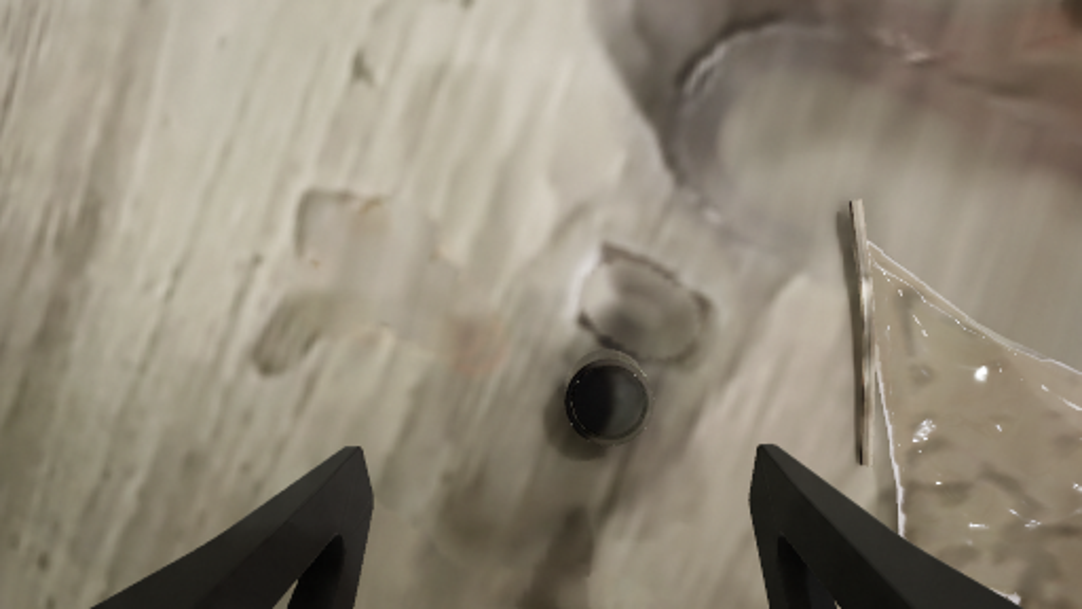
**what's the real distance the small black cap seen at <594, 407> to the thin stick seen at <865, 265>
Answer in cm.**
8.5

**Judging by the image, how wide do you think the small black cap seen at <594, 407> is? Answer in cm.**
2.4

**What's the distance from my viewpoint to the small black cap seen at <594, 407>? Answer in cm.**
17.2

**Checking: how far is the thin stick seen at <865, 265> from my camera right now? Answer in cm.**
17.3

